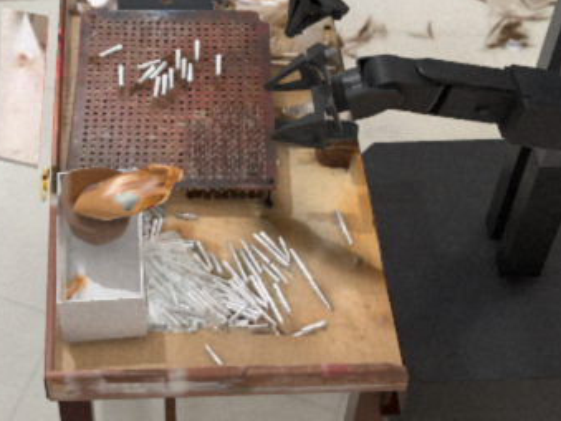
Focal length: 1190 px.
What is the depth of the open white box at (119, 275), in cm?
168.6
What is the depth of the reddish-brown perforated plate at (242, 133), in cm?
194.9
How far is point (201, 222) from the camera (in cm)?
184.1
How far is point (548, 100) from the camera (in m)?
1.740
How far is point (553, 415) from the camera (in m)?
2.382
